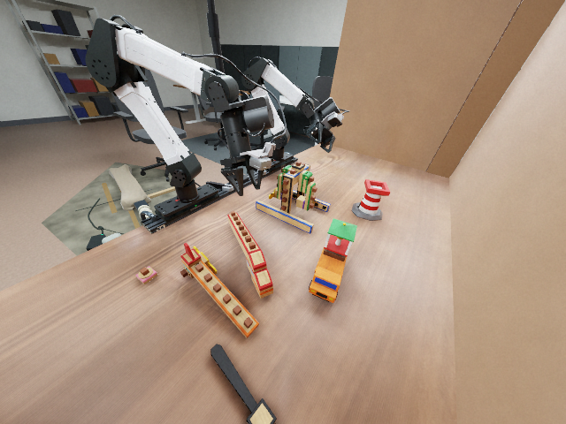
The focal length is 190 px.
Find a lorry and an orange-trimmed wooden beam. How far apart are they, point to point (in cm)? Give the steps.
Lorry: at (326, 268), depth ≈ 47.0 cm
Orange-trimmed wooden beam: at (212, 289), depth ≈ 40.3 cm
Offset in the image plane ≈ 25.8 cm
Depth offset = 47.0 - 40.3 = 6.7 cm
Straight-line distance = √(offset in the image plane² + depth offset²) = √(25.8² + 6.7²) = 26.7 cm
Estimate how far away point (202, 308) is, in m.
0.405
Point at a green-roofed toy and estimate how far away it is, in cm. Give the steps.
Position in the image: (342, 246)
Opposite edges: (335, 252), (345, 221)
Span in the image = √((345 - 335)² + (252 - 221)²) = 33 px
Physical span ≈ 8.2 cm
Distance from the camera = focal length × physical span / span in the image = 190 × 8.2 / 33 = 47.2 cm
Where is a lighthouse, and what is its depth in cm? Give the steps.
Position in the image: (377, 189)
Opposite edges: (365, 219), (377, 181)
Span in the image = √((377 - 365)² + (219 - 181)²) = 40 px
Physical span ≈ 14.2 cm
Distance from the camera = focal length × physical span / span in the image = 190 × 14.2 / 40 = 67.5 cm
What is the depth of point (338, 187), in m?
0.871
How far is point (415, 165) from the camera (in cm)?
111.3
